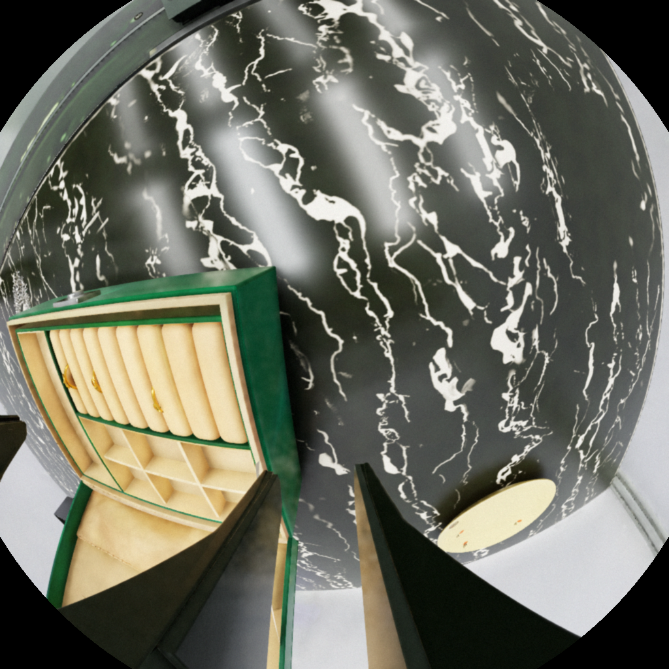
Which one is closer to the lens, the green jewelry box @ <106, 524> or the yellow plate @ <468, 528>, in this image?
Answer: green jewelry box
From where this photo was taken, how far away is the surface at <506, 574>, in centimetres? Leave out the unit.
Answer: 25.8
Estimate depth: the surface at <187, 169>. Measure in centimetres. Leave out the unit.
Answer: 12.3
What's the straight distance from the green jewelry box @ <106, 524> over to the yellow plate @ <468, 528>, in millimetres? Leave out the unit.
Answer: 387
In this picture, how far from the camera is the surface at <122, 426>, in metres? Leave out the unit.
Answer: 0.120
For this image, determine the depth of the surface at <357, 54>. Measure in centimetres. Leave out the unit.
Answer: 9.5
